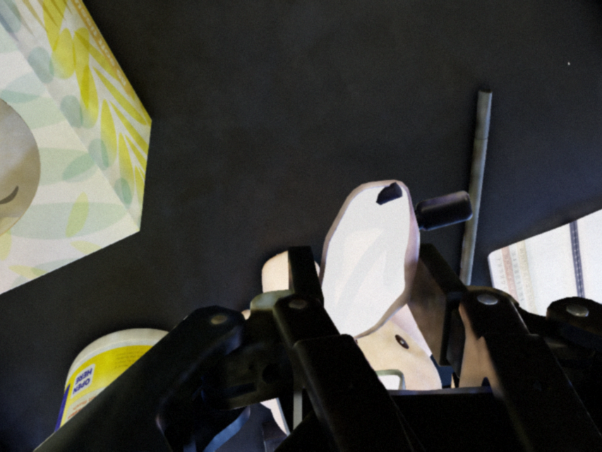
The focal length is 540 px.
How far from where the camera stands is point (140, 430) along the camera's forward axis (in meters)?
0.09

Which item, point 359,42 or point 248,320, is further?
point 359,42

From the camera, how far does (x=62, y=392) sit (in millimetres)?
414

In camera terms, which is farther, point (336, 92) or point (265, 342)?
point (336, 92)

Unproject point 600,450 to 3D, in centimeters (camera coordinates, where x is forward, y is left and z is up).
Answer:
(7.9, -4.3, -3.2)

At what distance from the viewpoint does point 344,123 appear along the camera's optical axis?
0.34m

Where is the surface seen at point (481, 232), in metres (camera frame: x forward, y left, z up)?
(0.409, -0.135, -0.005)

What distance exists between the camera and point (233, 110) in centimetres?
32.6

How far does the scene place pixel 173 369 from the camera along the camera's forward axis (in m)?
0.10

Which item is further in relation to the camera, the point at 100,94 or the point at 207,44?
the point at 207,44

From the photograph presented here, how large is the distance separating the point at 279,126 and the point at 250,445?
0.988ft

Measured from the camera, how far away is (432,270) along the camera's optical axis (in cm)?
15.3

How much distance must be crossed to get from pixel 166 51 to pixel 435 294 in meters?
0.22

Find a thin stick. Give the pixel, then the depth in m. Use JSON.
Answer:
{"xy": [466, 267], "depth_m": 0.413}

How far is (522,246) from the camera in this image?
16.56 inches

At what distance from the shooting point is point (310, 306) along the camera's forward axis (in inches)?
4.97

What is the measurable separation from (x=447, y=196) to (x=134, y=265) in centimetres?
26.2

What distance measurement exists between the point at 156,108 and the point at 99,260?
0.11m
